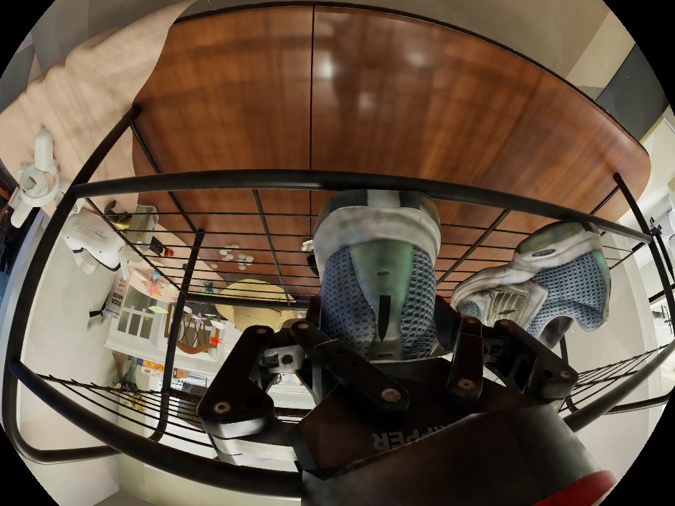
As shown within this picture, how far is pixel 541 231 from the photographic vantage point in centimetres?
18.5

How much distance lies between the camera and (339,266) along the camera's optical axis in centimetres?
12.8

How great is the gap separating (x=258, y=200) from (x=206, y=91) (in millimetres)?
174

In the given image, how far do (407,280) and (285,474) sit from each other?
104mm

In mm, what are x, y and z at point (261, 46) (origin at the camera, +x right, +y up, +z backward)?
(-72, 201, -184)

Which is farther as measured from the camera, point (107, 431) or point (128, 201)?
point (128, 201)

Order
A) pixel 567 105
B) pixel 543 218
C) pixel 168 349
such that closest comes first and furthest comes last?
pixel 567 105 → pixel 168 349 → pixel 543 218

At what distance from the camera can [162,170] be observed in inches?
12.60

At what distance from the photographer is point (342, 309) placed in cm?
11.9

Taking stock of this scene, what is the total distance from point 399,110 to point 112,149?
0.41 meters

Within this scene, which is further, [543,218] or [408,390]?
[543,218]

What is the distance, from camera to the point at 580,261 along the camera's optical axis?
0.495 feet

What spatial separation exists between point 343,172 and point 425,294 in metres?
0.09

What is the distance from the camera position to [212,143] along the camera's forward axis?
28.9cm

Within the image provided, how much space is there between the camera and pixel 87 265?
1.406 ft

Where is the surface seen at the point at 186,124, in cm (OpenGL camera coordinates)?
(-19.0, 16.4, -25.6)

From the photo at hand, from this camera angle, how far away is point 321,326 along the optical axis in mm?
138

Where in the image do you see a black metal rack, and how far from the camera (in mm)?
[216, 470], 73 mm
